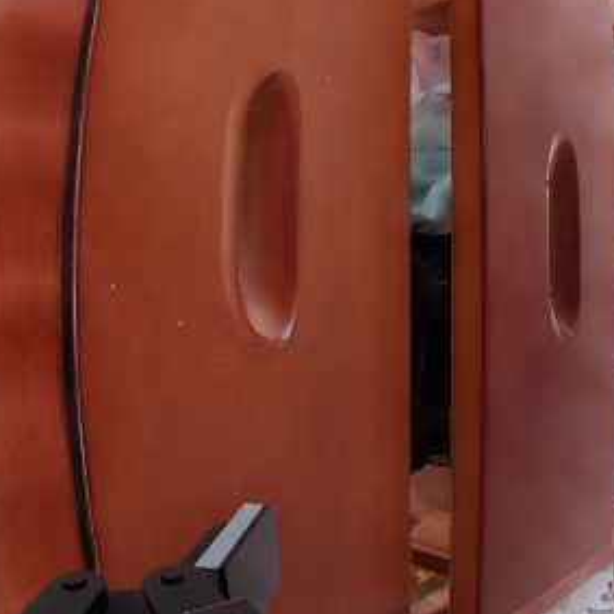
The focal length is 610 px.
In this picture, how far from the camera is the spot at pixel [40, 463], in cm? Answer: 16.4 centimetres
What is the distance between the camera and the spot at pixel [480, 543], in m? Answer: 0.238 metres
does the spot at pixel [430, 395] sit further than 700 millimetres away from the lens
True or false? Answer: false
